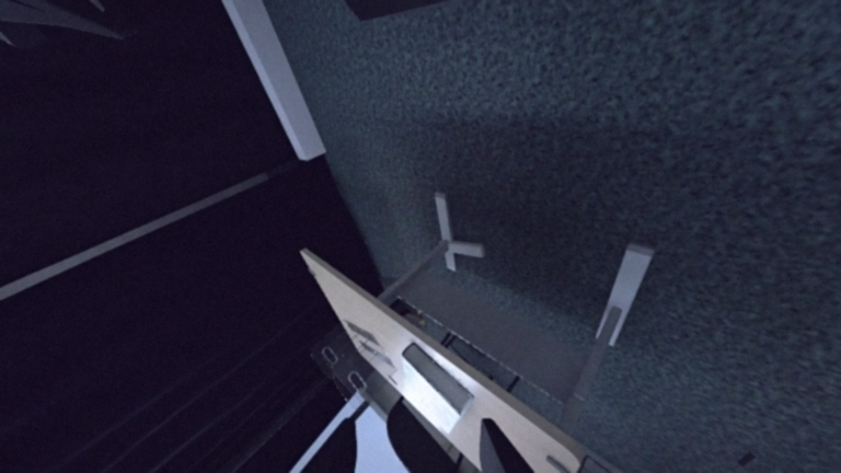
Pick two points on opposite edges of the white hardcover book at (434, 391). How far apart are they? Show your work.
Actual span ≈ 15.0 cm
Opposite edges: (401, 361), (462, 416)
Span in the image = √((462 − 401)² + (416 − 361)²) = 82 px
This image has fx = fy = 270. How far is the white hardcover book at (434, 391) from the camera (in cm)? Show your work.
Distance from the camera = focal length × actual span ÷ span in the image = 270 × 15.0 ÷ 82 = 49.4 cm
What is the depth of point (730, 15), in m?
0.466
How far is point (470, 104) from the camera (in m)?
0.889
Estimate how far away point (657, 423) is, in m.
1.100
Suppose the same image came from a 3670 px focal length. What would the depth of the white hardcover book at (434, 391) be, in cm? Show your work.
Distance from the camera = focal length × actual span ÷ span in the image = 3670 × 15.0 ÷ 82 = 671.3 cm
